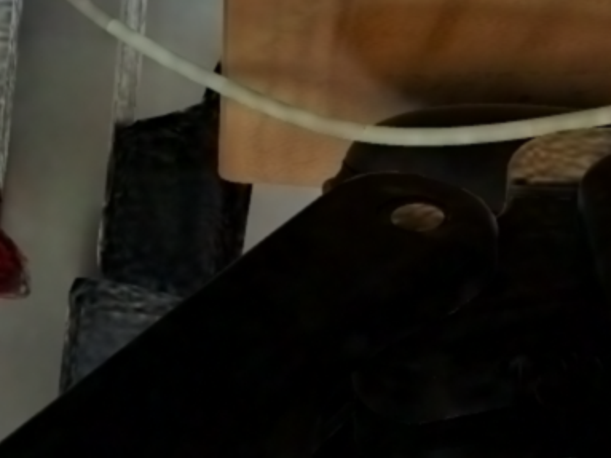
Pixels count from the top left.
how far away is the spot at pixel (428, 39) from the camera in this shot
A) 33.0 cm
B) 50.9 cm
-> A)
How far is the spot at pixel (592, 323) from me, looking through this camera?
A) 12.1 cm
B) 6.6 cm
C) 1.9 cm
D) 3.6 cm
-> A)
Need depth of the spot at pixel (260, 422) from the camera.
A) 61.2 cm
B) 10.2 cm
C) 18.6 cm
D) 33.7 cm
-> B)
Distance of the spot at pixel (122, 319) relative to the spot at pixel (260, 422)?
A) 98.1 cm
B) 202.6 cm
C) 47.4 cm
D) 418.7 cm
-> B)
